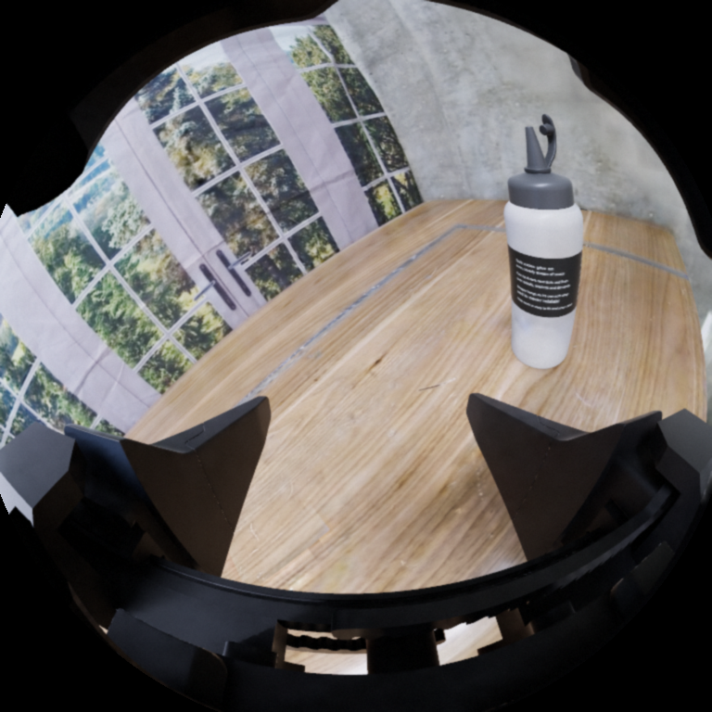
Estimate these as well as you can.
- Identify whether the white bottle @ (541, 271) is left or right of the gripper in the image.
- Right.
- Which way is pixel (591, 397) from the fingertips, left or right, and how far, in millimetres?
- Right by 195 mm.
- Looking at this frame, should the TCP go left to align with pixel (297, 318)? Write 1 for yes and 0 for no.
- 1
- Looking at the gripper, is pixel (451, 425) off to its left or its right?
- Right.
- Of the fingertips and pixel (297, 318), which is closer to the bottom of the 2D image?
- The fingertips.
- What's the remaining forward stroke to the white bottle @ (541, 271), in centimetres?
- About 5.4 cm.
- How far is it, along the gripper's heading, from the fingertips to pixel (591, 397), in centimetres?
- About 4.0 cm.
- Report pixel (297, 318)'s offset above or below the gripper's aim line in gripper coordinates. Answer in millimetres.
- Down by 27 mm.
